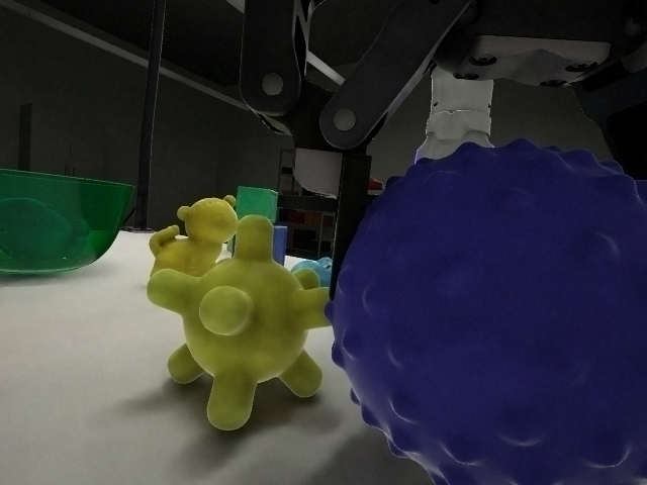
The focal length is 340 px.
Input: Work out how far the green bowl near (x=40, y=213) is from the camera's viewpoint. I need it in meters. Answer in JSON.
Output: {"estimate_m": 0.259}
Input: Pixel (x=297, y=333) vs pixel (x=394, y=403): is the first one nearer the camera? Answer in JSON.
Output: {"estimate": false}
Input: Estimate the camera's range to pixel (x=147, y=270). I need it in meters. Answer in JSON.
Output: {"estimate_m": 0.354}
Input: quick q: the yellow spiky toy near (x=275, y=305) farther from cam than pixel (x=536, y=406)? Answer in JSON.
Output: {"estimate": true}
Input: Pixel (x=184, y=413) is how far from the camera in meters? Answer in JSON.
Output: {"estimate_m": 0.119}
